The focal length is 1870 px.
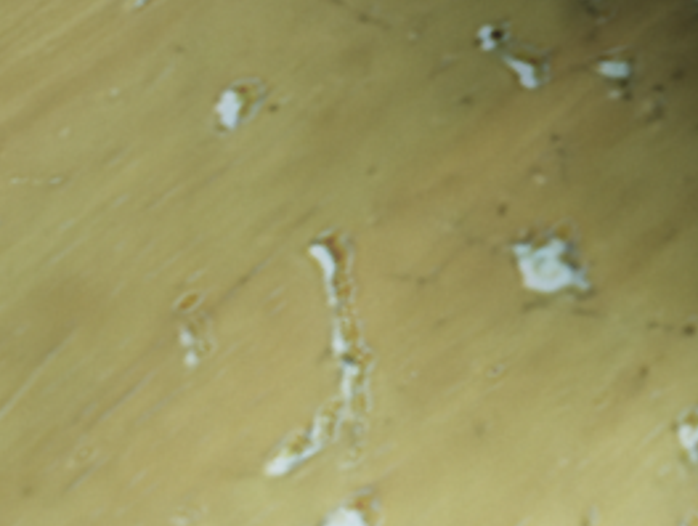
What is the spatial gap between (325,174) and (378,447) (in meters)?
0.044

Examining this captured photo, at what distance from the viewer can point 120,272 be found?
0.871ft

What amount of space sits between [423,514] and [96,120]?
0.078 meters

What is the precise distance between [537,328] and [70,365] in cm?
6.5

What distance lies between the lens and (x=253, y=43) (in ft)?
0.934

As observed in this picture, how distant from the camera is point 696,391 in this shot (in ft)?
0.834

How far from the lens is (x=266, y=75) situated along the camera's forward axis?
11.10 inches

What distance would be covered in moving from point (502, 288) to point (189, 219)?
1.81 inches

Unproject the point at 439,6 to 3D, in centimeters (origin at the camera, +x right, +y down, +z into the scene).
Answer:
(1.4, -3.9, 28.8)

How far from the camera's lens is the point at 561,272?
26.4 centimetres

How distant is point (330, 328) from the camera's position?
260 mm

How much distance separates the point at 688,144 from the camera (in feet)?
0.901

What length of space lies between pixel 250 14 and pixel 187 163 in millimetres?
28

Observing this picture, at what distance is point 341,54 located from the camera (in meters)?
0.284

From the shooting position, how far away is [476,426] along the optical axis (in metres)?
0.252

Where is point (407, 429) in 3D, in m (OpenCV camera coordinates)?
(0.008, 0.022, 0.252)

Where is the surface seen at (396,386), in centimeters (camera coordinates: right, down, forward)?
(0.7, 1.7, 25.5)

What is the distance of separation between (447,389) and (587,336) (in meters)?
0.021
